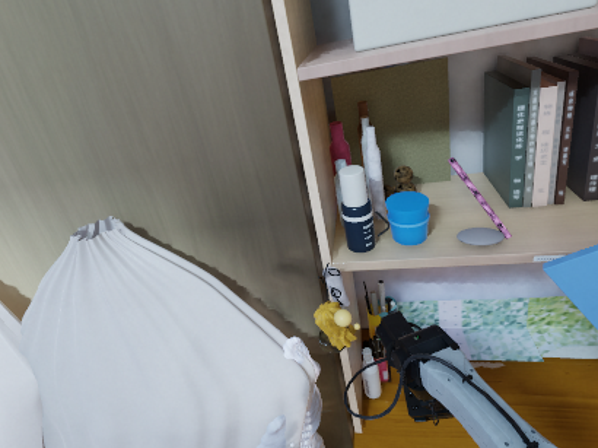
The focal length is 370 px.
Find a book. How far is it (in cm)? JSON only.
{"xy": [552, 95], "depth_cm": 59.7}
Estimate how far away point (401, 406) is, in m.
0.87
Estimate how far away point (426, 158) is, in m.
0.82
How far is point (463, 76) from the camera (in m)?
0.76
